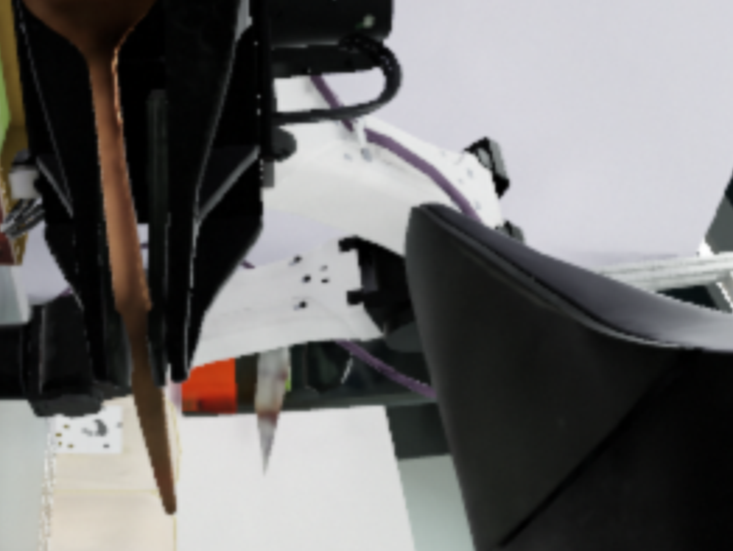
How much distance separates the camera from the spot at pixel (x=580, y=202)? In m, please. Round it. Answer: Approximately 1.08 meters.
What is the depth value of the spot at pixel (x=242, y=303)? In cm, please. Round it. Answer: Approximately 58 centimeters.
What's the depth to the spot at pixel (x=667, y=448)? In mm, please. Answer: Approximately 80 millimeters.
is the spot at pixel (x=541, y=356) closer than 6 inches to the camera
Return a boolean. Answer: True
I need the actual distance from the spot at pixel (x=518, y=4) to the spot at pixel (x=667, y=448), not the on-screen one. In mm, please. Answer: Approximately 838 millimeters.
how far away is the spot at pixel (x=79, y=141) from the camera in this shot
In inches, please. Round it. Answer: Approximately 7 inches.
